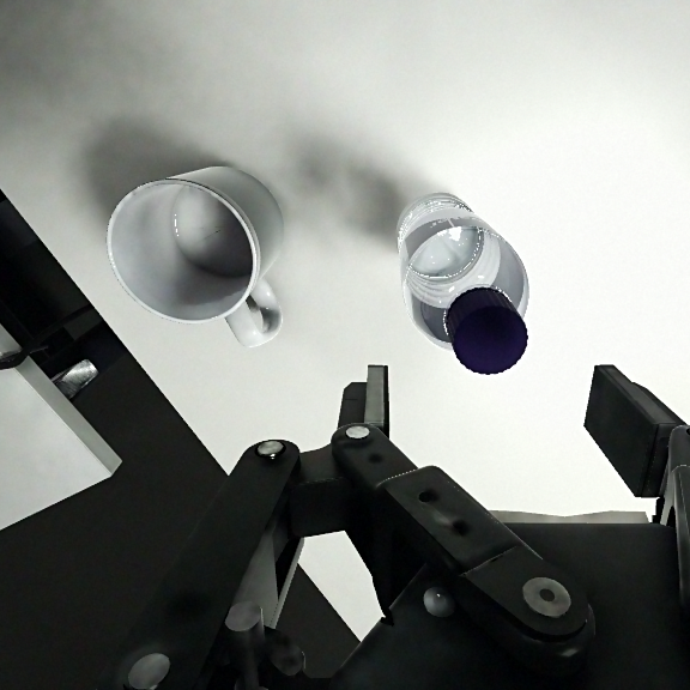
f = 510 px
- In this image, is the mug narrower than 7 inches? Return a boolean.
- True
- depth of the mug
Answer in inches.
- 15.8 inches, roughly.
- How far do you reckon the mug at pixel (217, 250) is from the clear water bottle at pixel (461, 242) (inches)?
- Roughly 9.4 inches in a straight line.
